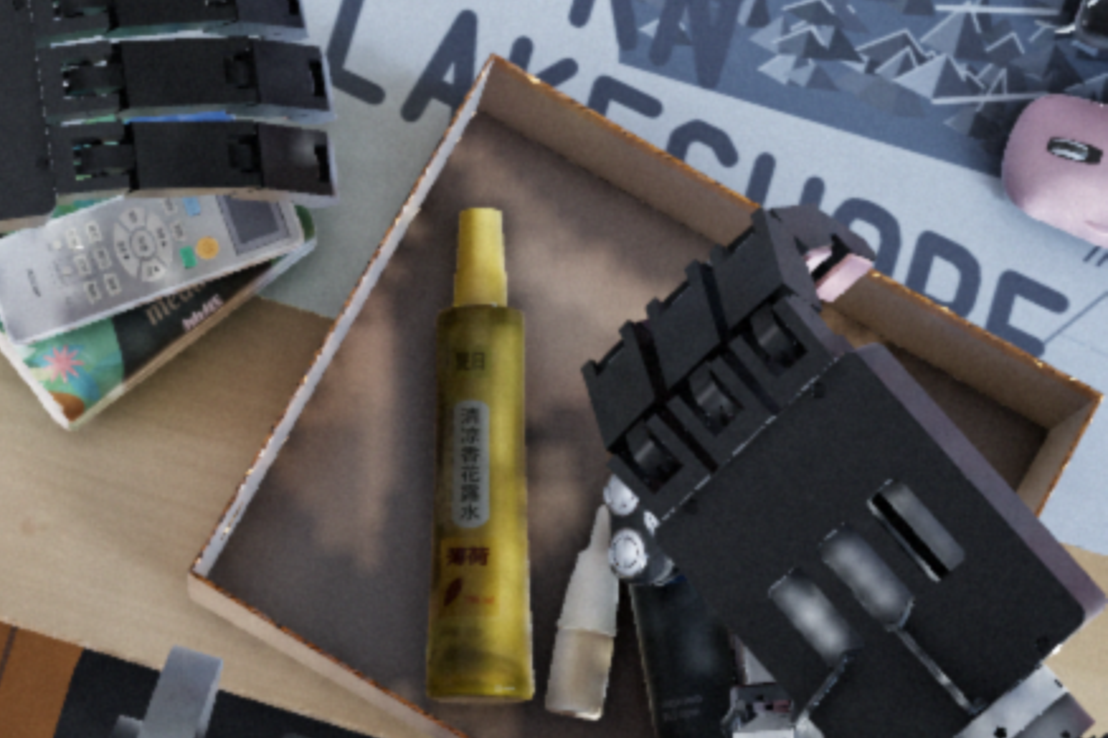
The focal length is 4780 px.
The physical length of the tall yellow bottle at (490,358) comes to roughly 0.17 meters.
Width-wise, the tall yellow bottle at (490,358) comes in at 0.04 meters.
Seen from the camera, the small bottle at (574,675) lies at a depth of 2.06 meters.
